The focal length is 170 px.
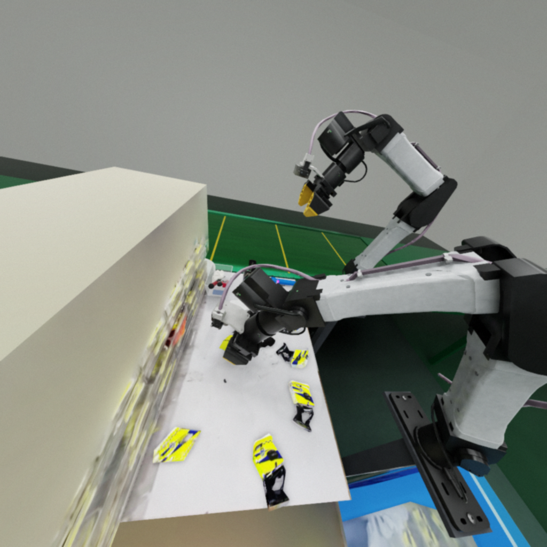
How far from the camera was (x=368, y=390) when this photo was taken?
1.203m

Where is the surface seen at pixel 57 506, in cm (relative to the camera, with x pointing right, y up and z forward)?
(-19.2, -20.7, 15.4)

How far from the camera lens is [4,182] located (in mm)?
970

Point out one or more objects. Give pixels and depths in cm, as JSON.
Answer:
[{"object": "yellow decal panel", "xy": [295, 389], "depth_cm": 41.4}]

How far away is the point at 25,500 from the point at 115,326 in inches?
5.03

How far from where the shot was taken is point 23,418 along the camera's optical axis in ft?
0.393

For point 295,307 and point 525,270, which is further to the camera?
point 295,307

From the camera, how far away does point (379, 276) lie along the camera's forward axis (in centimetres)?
22.5

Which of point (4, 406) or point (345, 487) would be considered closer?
point (4, 406)

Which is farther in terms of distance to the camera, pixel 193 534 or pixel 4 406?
pixel 193 534

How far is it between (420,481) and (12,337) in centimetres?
133.0

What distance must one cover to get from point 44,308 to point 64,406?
0.089 metres

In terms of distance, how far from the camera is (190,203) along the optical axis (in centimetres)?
39.2

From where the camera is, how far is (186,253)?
0.400 meters

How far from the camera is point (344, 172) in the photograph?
1.564 ft

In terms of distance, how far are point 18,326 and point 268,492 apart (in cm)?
40.6

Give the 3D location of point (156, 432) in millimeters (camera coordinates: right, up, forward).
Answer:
(-218, -297, 322)

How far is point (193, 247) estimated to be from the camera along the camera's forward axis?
1.461 ft
